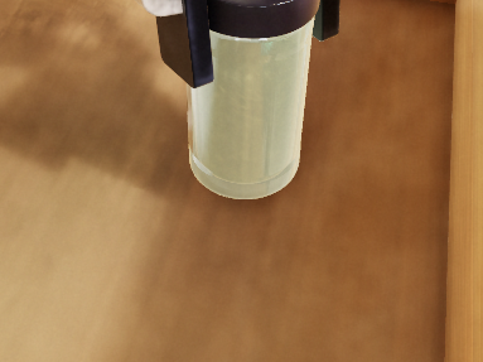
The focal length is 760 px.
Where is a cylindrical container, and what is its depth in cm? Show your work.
Location: (269, 72)
Edge pixels: (186, 99), (303, 111)
Apparent size = √((303 - 186)² + (111 - 99)²) = 118 px
Actual size ≈ 4.0 cm
Depth = focal length · actual size / apparent size = 760 · 4.0 / 118 = 25.8 cm
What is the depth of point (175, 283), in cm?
27.2
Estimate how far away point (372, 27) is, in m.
0.386
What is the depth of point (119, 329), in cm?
25.8
